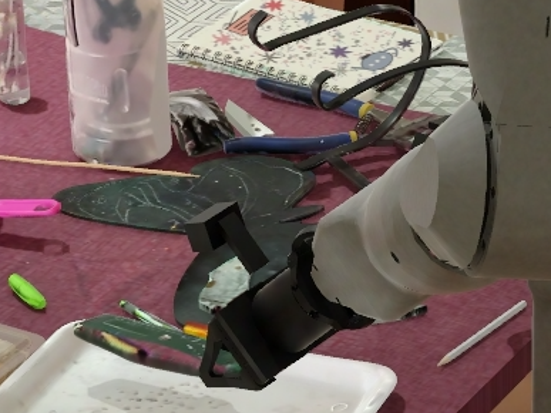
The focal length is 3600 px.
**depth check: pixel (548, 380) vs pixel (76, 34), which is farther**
I think pixel (76, 34).

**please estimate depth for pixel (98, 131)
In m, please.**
Roughly 3.28 meters.

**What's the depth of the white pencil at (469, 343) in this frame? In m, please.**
Approximately 2.98 meters.

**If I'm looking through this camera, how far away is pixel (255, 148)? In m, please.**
Close to 3.30 meters.

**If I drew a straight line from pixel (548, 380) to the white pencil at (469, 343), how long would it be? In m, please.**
Roughly 0.21 meters in a straight line.

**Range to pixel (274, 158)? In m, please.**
3.29 meters or so.

